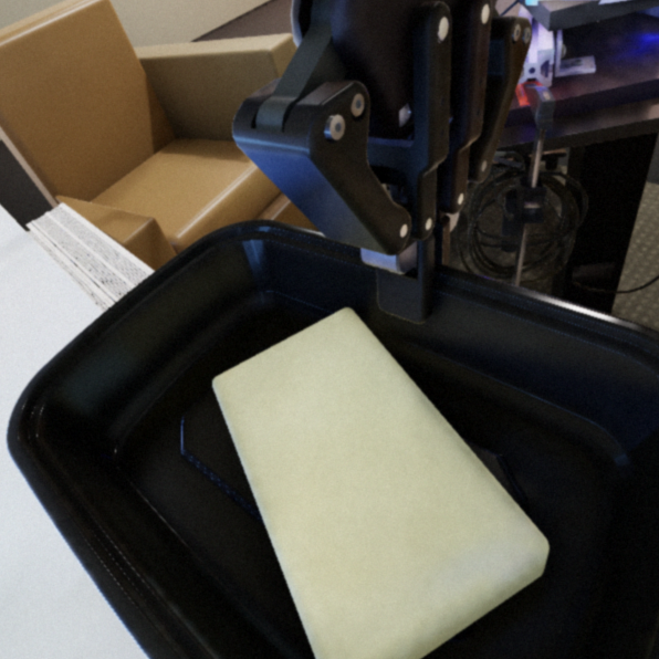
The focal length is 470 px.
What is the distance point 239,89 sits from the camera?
1.25 meters

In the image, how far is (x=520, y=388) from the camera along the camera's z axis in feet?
0.59

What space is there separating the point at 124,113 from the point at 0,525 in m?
1.42

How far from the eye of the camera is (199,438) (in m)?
0.20

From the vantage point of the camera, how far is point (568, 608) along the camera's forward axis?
0.458 ft

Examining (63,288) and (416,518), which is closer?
(416,518)

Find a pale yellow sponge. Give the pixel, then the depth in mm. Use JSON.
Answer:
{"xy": [428, 541], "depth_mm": 135}

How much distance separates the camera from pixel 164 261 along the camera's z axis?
3.560ft

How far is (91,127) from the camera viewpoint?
1306 mm

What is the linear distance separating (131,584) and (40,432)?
0.261 feet

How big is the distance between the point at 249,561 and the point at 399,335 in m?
0.10

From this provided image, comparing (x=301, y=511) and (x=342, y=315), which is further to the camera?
(x=342, y=315)

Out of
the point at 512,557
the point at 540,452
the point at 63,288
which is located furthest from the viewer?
the point at 63,288

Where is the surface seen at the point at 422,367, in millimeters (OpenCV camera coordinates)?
(40, 16, 203)

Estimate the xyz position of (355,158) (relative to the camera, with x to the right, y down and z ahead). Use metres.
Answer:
(0.006, -0.042, 0.111)

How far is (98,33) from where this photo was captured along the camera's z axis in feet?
4.08

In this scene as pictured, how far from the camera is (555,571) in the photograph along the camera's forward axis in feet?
0.48

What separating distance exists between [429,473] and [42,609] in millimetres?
217
